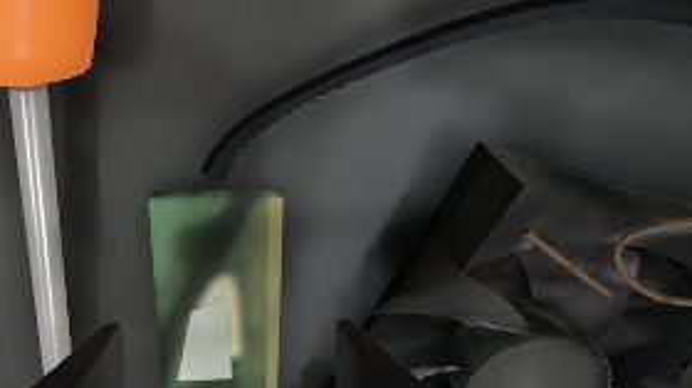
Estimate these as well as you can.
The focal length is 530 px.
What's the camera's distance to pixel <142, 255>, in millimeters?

124 mm

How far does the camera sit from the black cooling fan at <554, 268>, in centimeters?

13.2 cm

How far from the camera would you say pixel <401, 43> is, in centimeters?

10.5 cm

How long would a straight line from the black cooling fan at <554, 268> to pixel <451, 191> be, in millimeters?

27 mm

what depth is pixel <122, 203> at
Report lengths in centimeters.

11.6 cm

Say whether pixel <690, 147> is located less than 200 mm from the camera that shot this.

yes

